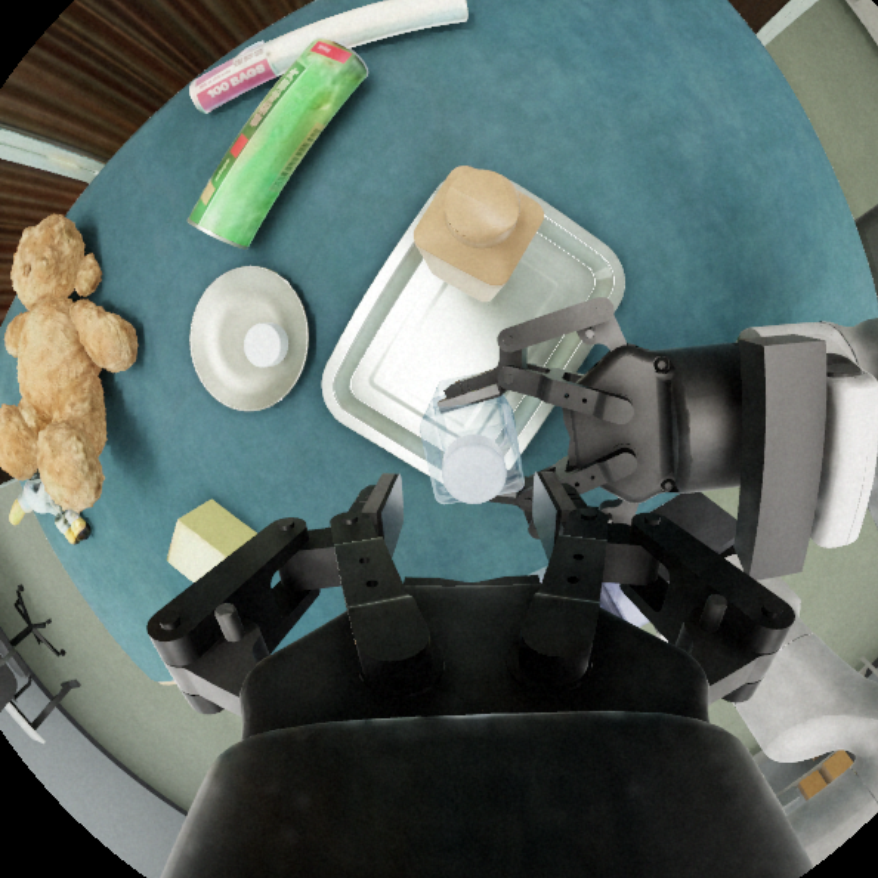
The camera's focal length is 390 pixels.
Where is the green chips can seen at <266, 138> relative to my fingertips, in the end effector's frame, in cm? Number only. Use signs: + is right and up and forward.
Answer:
(-15.8, +22.8, +13.3)
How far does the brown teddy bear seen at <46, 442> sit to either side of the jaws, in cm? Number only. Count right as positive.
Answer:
-39.7
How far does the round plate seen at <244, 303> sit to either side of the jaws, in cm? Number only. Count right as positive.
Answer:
-20.5
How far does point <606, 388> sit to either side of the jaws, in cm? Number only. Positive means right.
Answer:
+6.7
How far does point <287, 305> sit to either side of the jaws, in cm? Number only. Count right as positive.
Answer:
-15.7
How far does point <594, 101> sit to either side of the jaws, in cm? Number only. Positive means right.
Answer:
+12.4
